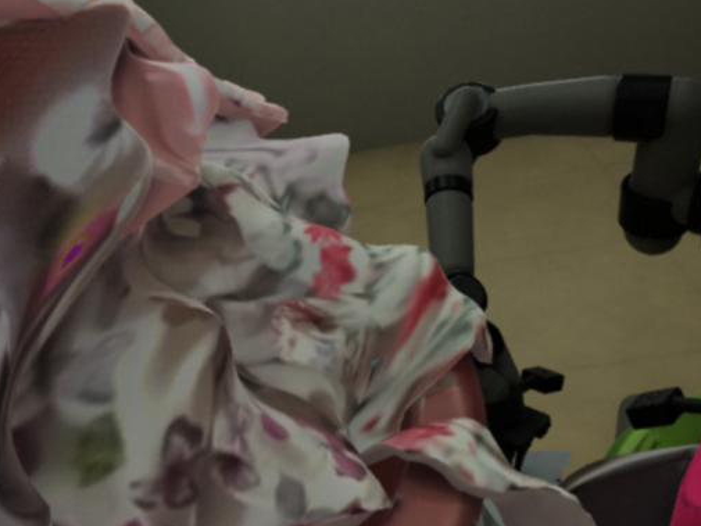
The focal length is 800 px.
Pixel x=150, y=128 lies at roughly 11.3 inches from the camera.
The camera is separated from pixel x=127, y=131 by 9.8 inches.
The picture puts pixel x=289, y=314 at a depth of 13.9 inches.
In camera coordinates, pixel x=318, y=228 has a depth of 15.0 inches.
